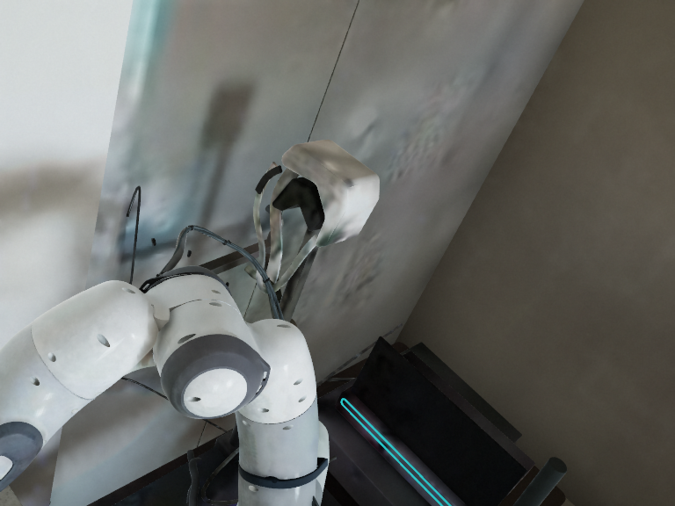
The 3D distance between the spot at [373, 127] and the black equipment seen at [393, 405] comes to 2.2 ft.
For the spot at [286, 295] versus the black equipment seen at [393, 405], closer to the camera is the spot at [286, 295].
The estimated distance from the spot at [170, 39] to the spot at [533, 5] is 3.9 ft.
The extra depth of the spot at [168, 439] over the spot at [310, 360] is 3.5 ft.
